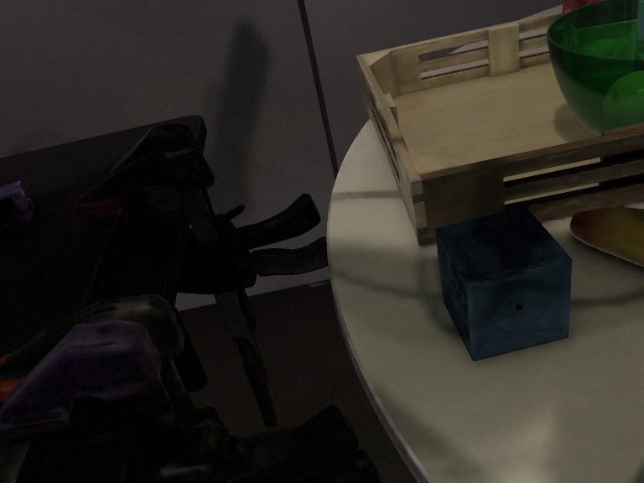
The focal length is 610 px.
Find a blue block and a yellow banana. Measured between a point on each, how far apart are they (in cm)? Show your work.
Blue block: at (500, 288), depth ≈ 30.8 cm
Yellow banana: at (627, 234), depth ≈ 35.2 cm
Difference across the image ≈ 9.1 cm
Depth difference = 35.2 - 30.8 = 4.4 cm
Straight-line distance = √(difference across the image² + depth difference²) = √(9.1² + 4.4²) = 10.1 cm
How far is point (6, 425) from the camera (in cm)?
27.4
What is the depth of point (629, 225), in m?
0.352
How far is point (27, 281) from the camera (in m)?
0.398
